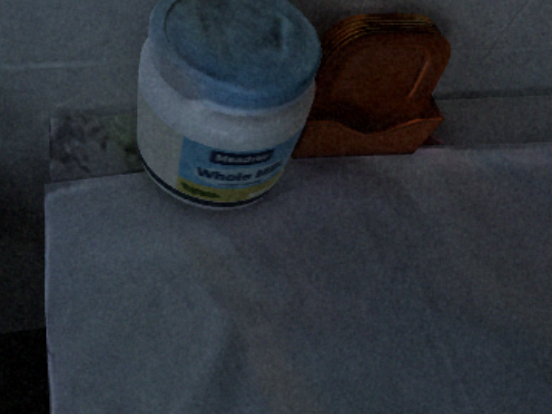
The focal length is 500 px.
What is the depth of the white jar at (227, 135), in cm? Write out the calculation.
True span ≈ 14.8 cm
Edges: (137, 114), (291, 151)
Span in the image = √((291 - 137)² + (151 - 114)²) = 158 px
Distance from the camera = focal length × true span / span in the image = 500 × 14.8 / 158 = 46.8 cm
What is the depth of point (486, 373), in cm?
46.9
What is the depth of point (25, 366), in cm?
94.2
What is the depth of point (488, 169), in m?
0.61
